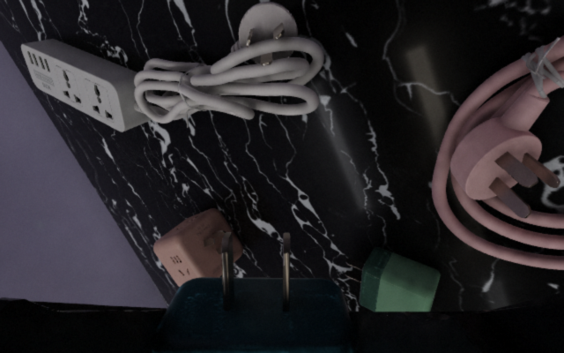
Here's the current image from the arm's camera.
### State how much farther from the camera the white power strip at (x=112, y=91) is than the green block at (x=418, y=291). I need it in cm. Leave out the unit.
8.1

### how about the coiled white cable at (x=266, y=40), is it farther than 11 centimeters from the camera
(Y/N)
Y

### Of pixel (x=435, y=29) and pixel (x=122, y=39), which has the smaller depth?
pixel (x=435, y=29)

